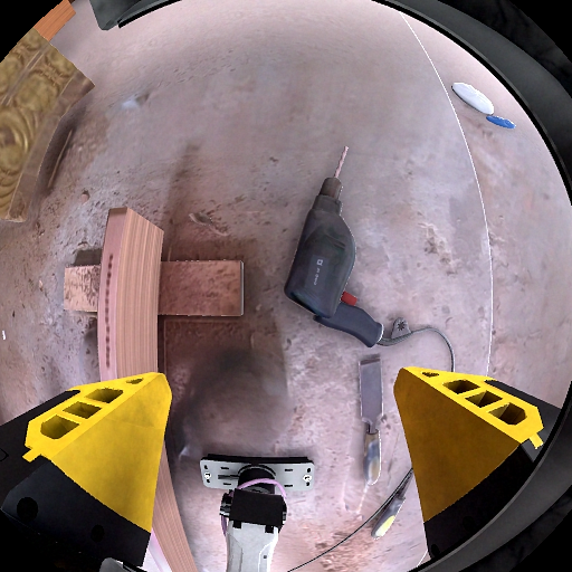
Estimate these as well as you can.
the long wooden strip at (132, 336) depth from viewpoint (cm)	27.5
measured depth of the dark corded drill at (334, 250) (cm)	33.9
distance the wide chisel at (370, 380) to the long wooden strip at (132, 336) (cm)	36.5
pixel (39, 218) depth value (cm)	37.7
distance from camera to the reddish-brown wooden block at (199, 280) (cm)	35.8
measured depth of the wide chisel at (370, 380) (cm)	37.9
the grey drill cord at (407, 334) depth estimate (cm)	38.4
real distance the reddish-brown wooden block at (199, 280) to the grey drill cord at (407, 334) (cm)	34.8
